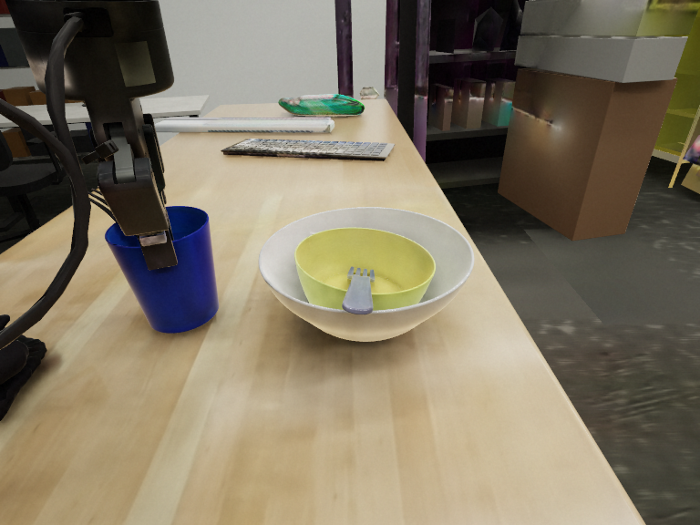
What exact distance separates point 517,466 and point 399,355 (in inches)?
4.59

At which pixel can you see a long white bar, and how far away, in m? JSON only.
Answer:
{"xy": [247, 122], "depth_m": 1.062}

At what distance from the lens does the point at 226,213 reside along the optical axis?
606mm

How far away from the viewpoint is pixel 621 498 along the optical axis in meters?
0.23

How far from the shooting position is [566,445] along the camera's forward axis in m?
0.26

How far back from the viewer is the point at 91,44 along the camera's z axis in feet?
0.69

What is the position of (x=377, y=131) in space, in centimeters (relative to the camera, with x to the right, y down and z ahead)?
(7.0, -33.1, 102.8)

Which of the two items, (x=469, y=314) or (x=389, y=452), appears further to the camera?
(x=469, y=314)

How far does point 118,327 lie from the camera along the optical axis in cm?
38.0

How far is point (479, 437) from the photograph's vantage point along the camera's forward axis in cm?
26.9

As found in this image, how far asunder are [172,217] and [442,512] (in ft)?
1.07

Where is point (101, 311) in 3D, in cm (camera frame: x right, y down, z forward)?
(-24.7, 4.8, 40.3)

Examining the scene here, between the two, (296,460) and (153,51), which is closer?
(153,51)

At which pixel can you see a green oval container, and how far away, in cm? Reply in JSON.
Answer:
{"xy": [324, 104], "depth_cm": 117.4}

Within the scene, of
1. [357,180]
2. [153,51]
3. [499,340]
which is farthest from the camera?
[357,180]

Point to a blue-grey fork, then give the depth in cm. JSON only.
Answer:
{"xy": [362, 291], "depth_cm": 27.1}

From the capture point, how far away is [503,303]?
392 mm

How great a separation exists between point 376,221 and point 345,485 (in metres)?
0.24

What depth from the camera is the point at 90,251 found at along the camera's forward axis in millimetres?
514

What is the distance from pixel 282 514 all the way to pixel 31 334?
0.30 meters

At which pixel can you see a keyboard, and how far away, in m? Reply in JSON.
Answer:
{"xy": [318, 151], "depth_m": 0.844}
